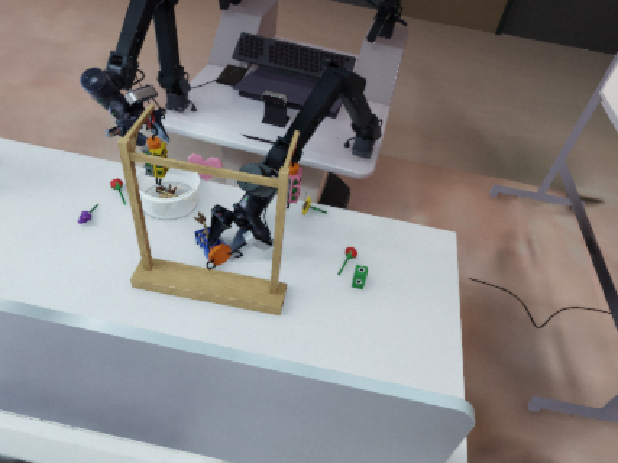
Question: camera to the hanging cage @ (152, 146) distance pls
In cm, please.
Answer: About 95.6 cm.

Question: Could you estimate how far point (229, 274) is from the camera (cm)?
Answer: About 107.7 cm.

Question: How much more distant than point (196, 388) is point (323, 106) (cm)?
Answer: About 43.5 cm.

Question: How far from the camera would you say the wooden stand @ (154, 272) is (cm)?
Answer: About 105.8 cm.

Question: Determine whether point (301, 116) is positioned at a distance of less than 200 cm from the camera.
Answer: Yep.

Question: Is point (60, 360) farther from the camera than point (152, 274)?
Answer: Nope.

